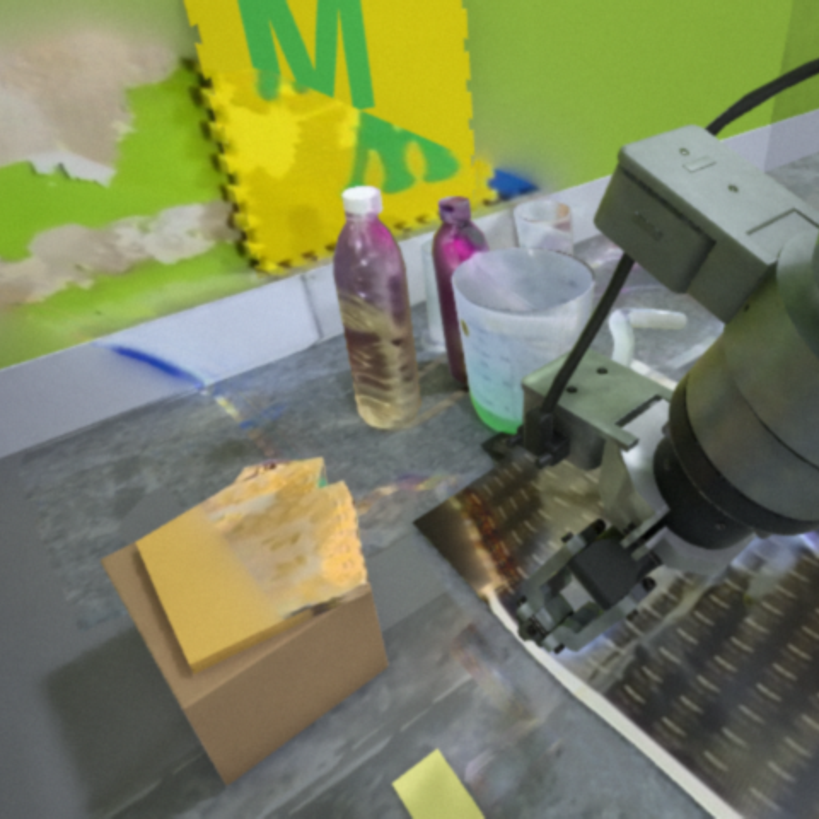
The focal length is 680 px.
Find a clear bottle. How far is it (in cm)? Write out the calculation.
Pixel: (383, 354)
Edge pixels: (343, 323), (411, 315)
Apparent size = √((411 − 343)² + (323 − 315)²) = 68 px
Physical size ≈ 5.9 cm
Depth = focal length × physical size ÷ apparent size = 680 × 5.9 ÷ 68 = 59.0 cm
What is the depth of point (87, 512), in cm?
57.4
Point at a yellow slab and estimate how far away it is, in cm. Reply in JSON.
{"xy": [307, 522], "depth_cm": 43.0}
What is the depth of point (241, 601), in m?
0.382
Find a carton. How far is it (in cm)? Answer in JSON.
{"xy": [284, 693], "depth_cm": 38.6}
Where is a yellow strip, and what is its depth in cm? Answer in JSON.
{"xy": [446, 799], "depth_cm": 37.7}
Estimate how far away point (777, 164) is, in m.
1.247
